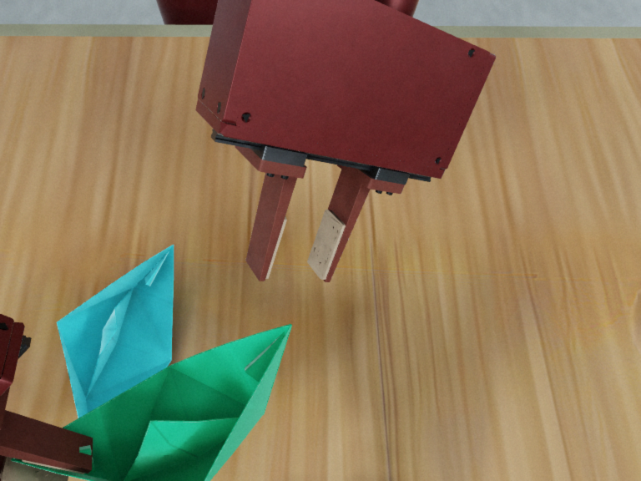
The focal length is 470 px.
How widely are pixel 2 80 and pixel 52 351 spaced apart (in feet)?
1.109

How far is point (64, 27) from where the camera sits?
1.912ft

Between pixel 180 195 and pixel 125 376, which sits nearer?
pixel 125 376

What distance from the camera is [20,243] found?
18.56 inches

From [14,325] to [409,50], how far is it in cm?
24.8

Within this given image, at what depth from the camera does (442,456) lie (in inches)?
16.06

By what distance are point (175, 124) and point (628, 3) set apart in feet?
5.601

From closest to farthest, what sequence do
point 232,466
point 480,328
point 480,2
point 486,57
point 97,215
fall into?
1. point 486,57
2. point 232,466
3. point 480,328
4. point 97,215
5. point 480,2

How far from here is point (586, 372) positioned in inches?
17.31

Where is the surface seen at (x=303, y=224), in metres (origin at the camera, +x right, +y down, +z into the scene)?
(-0.018, -0.017, 0.489)

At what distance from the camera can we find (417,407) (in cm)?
42.3

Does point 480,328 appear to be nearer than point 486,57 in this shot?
No

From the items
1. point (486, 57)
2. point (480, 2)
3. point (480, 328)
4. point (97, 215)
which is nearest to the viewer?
point (486, 57)

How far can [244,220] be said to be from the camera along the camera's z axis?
0.489 meters

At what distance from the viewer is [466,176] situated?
518mm

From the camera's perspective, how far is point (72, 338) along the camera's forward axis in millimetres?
398

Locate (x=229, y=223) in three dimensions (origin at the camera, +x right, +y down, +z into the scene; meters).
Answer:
(-0.094, -0.018, 0.487)

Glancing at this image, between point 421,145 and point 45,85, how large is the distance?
493 millimetres

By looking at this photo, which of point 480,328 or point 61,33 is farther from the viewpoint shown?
point 61,33

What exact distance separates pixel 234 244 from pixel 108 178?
158 millimetres

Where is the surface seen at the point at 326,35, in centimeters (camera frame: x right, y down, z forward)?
(0.3, -9.0, 20.4)

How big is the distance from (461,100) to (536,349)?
0.956ft

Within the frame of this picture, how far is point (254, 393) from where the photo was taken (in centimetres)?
29.8
